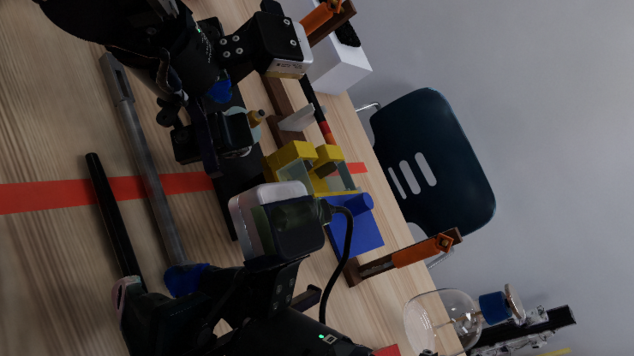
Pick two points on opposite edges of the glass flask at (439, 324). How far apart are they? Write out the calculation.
Real span: about 11.3 cm
Edge pixels: (404, 336), (481, 310)
Span in the image = sqrt((481 - 404)^2 + (336 - 310)^2) = 81 px
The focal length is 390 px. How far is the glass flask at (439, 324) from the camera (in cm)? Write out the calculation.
Distance = focal length * real span / span in the image = 390 * 11.3 / 81 = 54.4 cm
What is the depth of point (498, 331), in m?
1.87
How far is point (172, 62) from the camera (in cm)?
25.6
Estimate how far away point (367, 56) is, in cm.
121.7
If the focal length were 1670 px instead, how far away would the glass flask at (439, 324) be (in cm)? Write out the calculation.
Distance = focal length * real span / span in the image = 1670 * 11.3 / 81 = 233.0 cm
